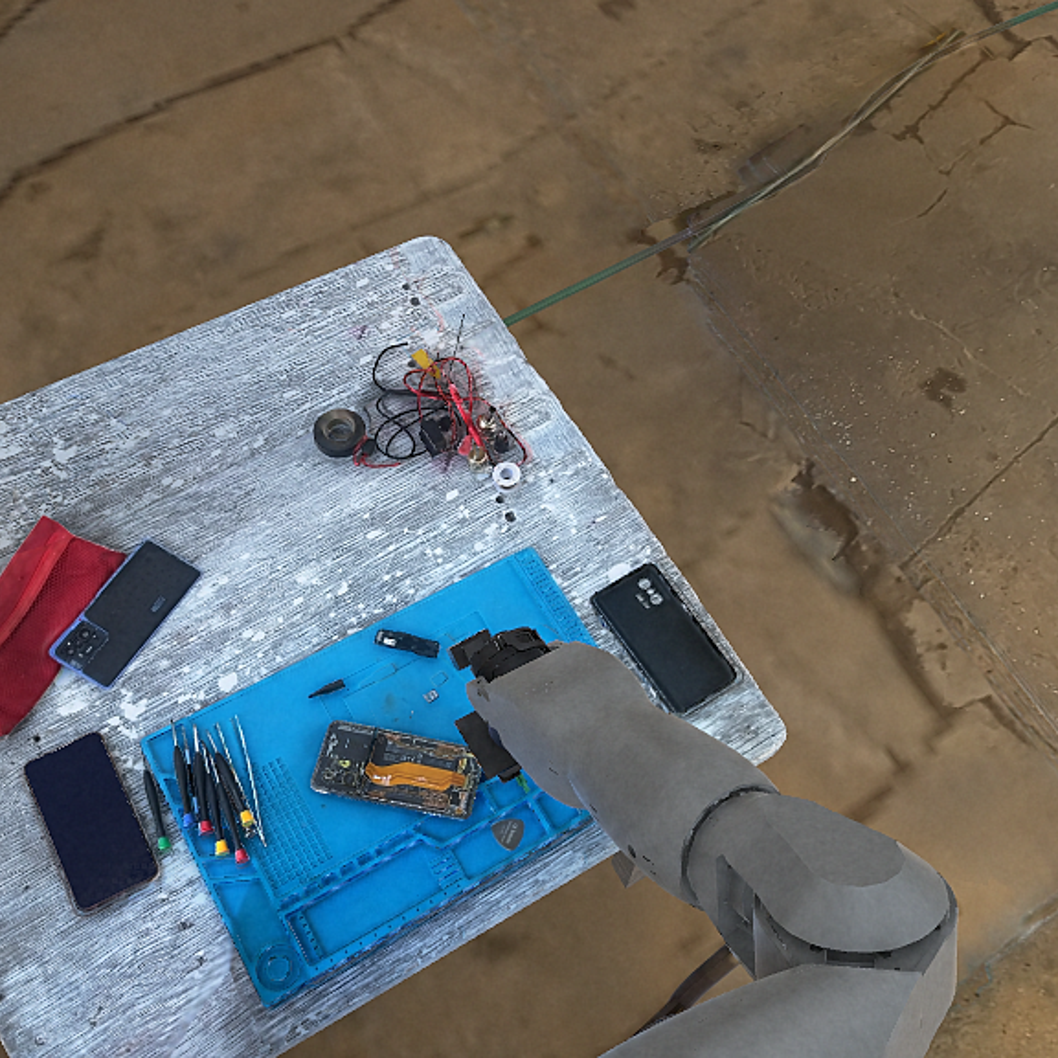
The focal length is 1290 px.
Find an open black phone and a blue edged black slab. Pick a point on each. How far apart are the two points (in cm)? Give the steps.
Open black phone: at (425, 777), depth: about 131.5 cm
Blue edged black slab: at (92, 649), depth: about 135.9 cm
Difference across the image: about 38.0 cm
Depth difference = 135.9 - 131.5 = 4.4 cm
Straight-line distance = sqrt(difference across the image^2 + depth difference^2) = sqrt(38.0^2 + 4.4^2) = 38.3 cm
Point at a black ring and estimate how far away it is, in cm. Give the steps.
Pixel: (324, 443)
Edges: (314, 433), (367, 433)
Size in pixels = 367 - 314 = 53 px
Real size: about 6.1 cm
Distance from the camera = focal length * real size / size in pixels = 1290 * 6.1 / 53 = 148.5 cm
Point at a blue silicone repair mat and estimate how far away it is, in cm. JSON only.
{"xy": [291, 910], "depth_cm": 124.1}
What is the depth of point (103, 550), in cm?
140.6
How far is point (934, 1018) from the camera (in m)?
0.718
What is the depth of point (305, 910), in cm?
125.2
